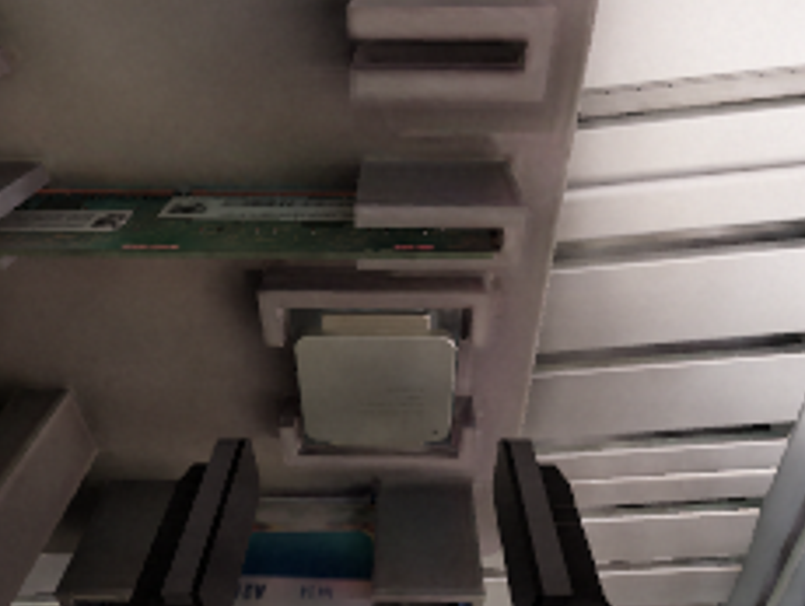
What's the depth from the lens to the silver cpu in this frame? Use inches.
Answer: ~5.9 inches.
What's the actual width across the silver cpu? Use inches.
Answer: ~1.7 inches.
